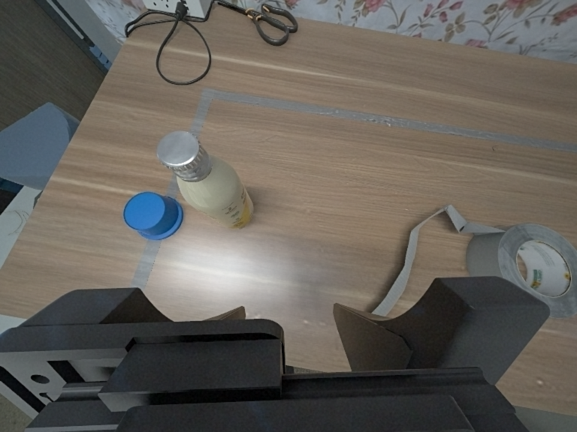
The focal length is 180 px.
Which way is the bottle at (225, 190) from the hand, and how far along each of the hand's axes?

6.4 cm to the left, 8.2 cm up, 7.6 cm forward

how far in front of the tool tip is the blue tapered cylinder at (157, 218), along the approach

approx. 14.7 cm

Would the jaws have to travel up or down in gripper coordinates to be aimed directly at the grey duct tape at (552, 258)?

down

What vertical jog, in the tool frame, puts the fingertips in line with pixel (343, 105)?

19.8 cm up

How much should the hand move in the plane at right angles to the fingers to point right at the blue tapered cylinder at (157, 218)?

19.8 cm to the left, 1.9 cm up

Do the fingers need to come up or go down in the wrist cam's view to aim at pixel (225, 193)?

up

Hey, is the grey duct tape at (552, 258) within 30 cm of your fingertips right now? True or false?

false

